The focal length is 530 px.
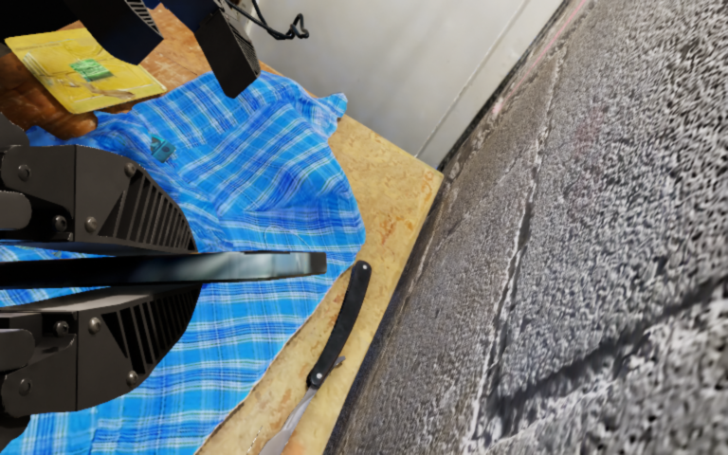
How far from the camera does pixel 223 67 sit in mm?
368

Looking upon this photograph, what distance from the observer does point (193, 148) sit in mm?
516

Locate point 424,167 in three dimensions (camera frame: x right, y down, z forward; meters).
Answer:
(0.076, -0.076, 0.673)

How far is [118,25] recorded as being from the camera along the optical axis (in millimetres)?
272

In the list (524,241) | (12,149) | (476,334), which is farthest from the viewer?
(524,241)

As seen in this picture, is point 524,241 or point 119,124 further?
point 119,124

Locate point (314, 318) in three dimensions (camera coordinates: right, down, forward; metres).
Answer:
(-0.044, 0.080, 0.472)

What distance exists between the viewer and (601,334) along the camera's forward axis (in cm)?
17.0

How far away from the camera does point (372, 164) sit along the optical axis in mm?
634

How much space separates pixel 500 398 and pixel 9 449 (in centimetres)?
30.2

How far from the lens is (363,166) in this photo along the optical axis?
626 millimetres

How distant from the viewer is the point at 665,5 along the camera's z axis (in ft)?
0.937

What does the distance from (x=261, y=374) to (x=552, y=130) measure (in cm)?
27.9

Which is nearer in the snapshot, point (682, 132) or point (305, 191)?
point (682, 132)

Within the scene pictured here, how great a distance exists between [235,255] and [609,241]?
13.8 centimetres

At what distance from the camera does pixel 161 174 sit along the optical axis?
46.3 cm

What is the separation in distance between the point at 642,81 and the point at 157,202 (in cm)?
23.1
